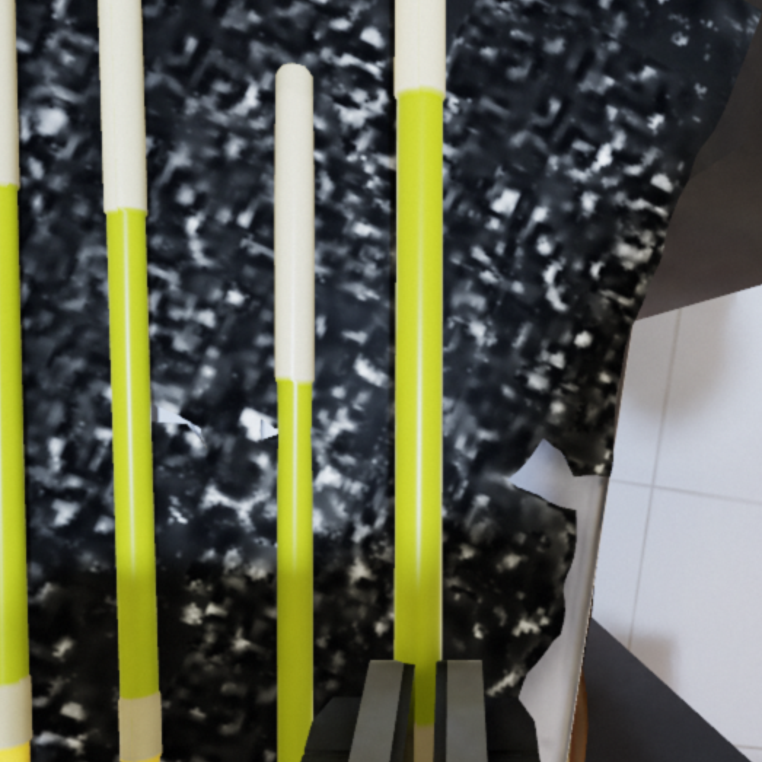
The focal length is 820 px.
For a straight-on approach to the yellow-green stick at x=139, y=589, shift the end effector 5.6 cm left and 0.1 cm up.
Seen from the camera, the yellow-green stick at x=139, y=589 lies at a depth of 15.5 cm.
